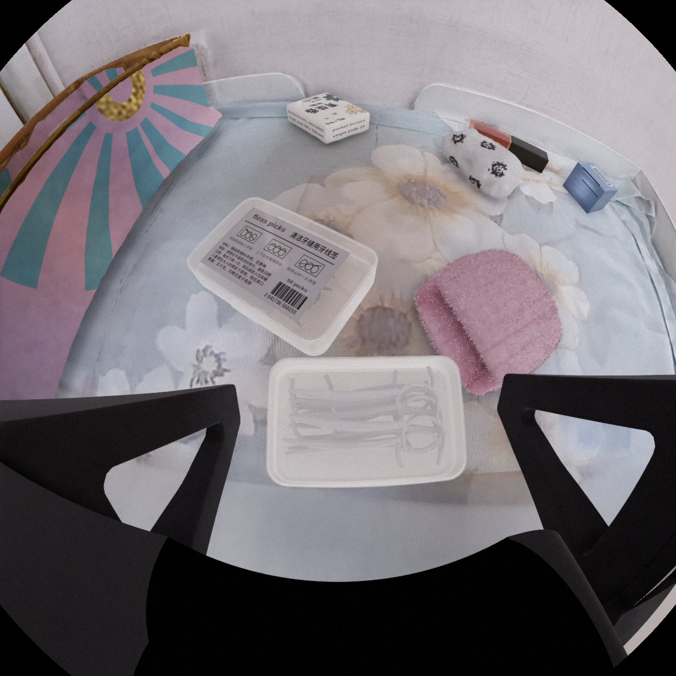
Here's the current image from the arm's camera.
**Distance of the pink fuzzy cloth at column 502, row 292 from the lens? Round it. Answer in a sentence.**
Seen from the camera, the pink fuzzy cloth at column 502, row 292 lies at a depth of 5 inches.

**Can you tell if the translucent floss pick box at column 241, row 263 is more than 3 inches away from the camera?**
Yes

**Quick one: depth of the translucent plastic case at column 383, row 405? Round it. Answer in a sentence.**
From where the picture was taken, the translucent plastic case at column 383, row 405 is about 4 inches away.

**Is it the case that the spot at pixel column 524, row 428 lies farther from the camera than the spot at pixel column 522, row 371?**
No

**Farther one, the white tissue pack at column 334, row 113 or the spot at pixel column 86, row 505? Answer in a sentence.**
Comparing how far the white tissue pack at column 334, row 113 and the spot at pixel column 86, row 505 are from the camera, the farther is the white tissue pack at column 334, row 113.

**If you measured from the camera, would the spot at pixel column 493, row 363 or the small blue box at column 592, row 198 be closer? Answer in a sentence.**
Comparing how far the spot at pixel column 493, row 363 and the small blue box at column 592, row 198 are from the camera, the nearer is the spot at pixel column 493, row 363.

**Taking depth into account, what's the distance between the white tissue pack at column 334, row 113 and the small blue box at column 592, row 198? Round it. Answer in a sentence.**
Going straight from the white tissue pack at column 334, row 113 to the small blue box at column 592, row 198 covers 9 inches.

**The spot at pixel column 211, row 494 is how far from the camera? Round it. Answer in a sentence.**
The z-distance from the camera to the spot at pixel column 211, row 494 is 3 inches.

